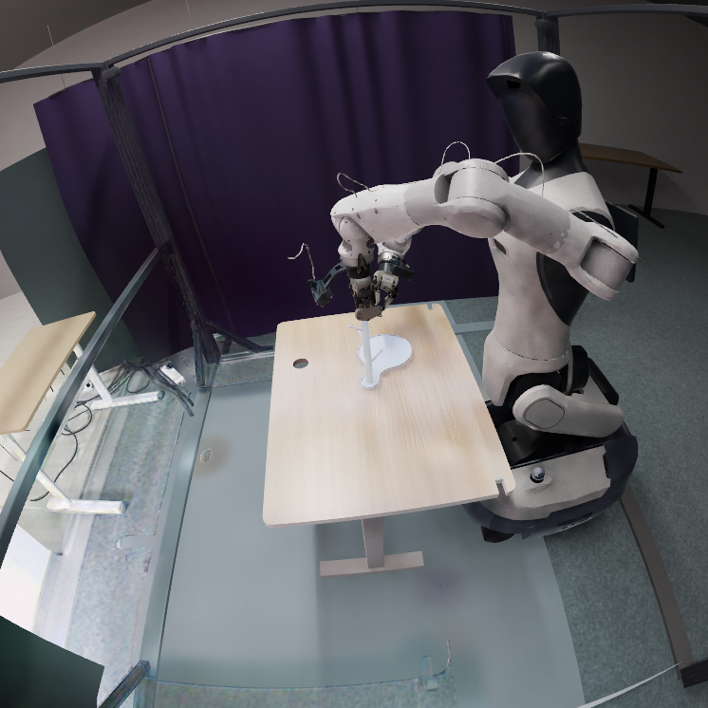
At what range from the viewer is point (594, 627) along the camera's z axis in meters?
1.015

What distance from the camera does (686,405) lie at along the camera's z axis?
172.3 cm

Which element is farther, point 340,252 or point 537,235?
point 340,252

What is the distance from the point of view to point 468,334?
2320 mm

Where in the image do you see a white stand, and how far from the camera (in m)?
(395, 354), 1.252 m

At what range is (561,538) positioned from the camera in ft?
4.299

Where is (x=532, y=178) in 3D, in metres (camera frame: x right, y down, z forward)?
(0.405, -0.397, 0.801)

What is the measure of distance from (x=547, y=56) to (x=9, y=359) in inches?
96.35

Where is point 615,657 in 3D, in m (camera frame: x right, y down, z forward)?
(0.942, 0.984, 0.911)

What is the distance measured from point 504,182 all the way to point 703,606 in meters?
1.696

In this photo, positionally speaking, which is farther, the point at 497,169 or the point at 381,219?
the point at 381,219

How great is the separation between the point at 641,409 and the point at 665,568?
865 mm

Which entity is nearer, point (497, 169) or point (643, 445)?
point (497, 169)

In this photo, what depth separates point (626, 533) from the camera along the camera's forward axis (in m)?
1.268

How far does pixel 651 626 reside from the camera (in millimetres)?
957

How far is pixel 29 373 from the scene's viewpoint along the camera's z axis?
143.6 cm

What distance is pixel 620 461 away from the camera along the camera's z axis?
3.790 ft

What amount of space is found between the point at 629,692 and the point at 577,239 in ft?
4.654
